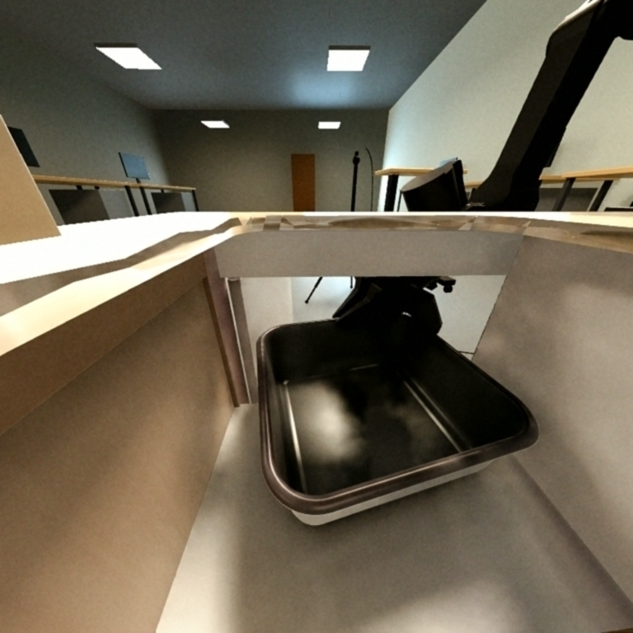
Which has more distance from the camera: the surface at (x=382, y=340) or the surface at (x=527, y=520)? the surface at (x=382, y=340)
Tell me the distance from the camera to the surface at (x=557, y=333). roughly 19.5 centimetres
depth from camera for the surface at (x=592, y=58) roughly 22.2 centimetres
